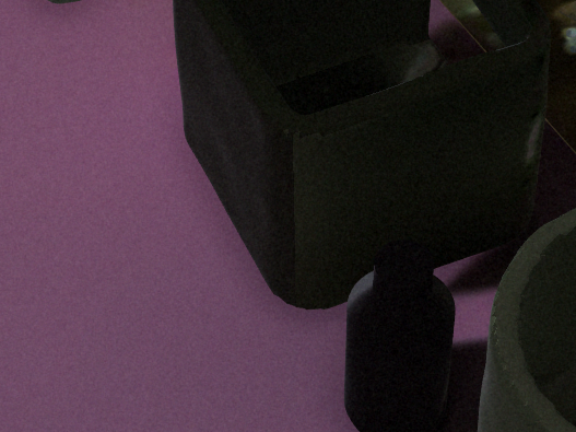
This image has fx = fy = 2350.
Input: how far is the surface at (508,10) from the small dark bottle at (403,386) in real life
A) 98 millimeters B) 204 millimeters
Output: A
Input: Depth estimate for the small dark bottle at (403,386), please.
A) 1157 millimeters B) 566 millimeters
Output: B
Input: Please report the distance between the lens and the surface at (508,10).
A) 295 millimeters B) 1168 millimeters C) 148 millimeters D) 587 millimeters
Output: D
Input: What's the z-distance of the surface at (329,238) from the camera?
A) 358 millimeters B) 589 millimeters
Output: B
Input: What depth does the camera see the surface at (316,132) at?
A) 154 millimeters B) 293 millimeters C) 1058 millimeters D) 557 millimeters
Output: D
